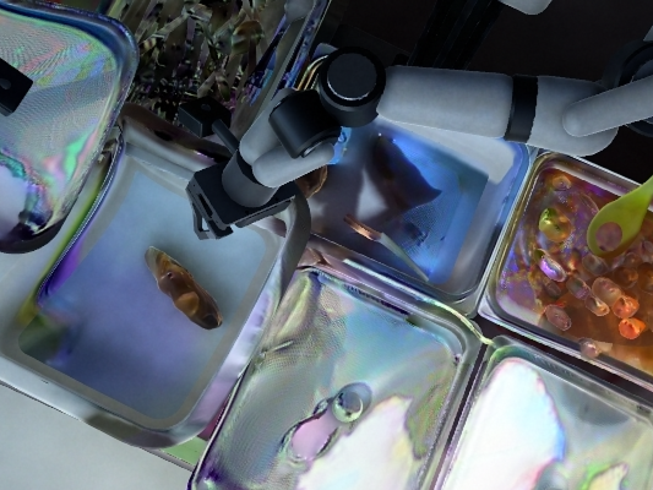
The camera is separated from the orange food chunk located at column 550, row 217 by 1.20 m.
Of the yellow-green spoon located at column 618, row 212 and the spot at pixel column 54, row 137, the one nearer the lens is the spot at pixel column 54, row 137.
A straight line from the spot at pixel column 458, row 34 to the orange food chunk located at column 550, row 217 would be 0.49 m long.
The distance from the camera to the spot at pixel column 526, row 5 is 1.19 m.
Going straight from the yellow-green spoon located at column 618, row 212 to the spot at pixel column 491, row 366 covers 0.29 m.
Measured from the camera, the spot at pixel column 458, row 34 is 1.56 m away.
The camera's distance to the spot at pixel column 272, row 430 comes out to 1.05 m.
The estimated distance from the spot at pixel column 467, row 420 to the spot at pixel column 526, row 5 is 0.54 m.
